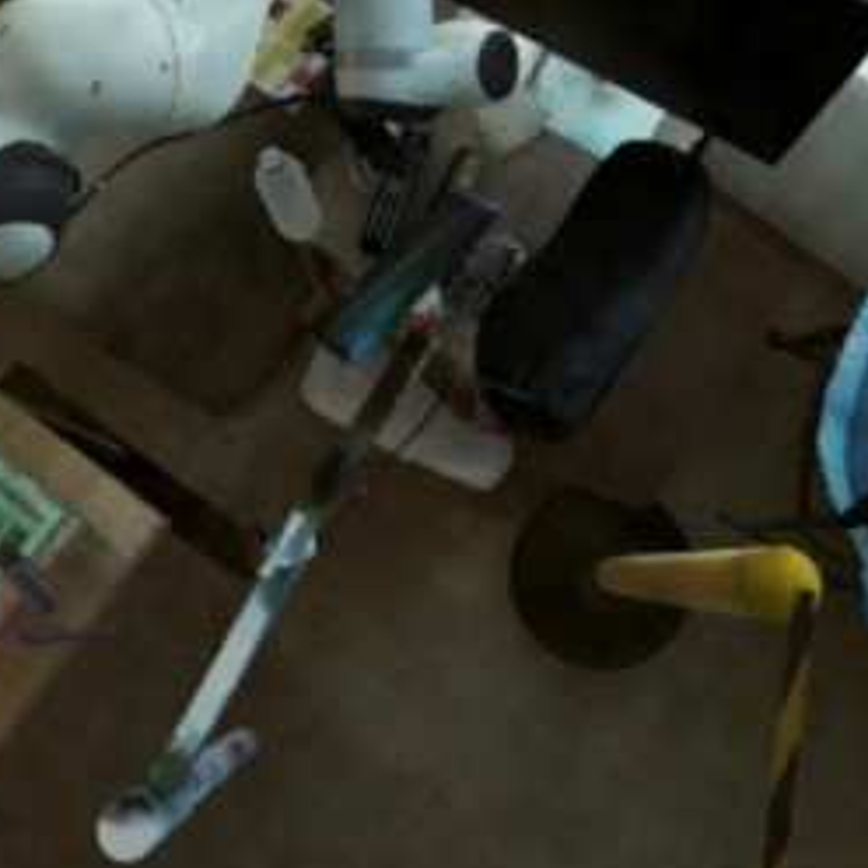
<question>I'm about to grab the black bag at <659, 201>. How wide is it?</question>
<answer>0.164m.</answer>
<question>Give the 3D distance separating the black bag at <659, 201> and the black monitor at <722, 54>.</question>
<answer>0.184m.</answer>
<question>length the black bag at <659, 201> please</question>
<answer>0.411m.</answer>
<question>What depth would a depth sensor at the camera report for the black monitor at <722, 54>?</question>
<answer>0.999m.</answer>
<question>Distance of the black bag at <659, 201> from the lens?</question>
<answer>1.072m.</answer>
